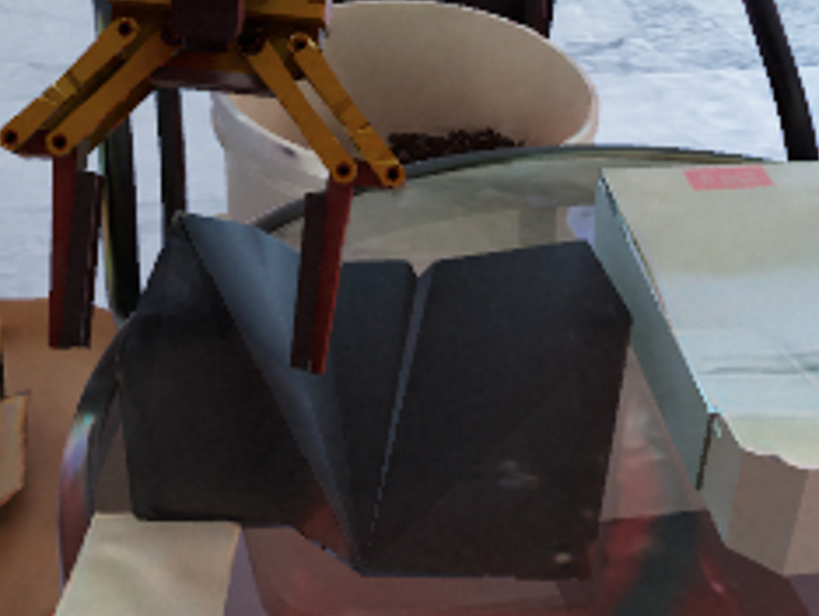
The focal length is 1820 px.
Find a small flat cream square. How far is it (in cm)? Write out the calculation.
Location: (145, 561)
Opposite edges: (70, 577), (227, 592)
Size in pixels = √((227 - 70)² + (592 - 577)²) = 158 px
True size ≈ 6.1 cm
Depth = focal length · true size / size in pixels = 1820 · 6.1 / 158 = 70.3 cm
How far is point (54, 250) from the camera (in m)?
0.685
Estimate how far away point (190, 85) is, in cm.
69.3
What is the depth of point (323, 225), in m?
0.686
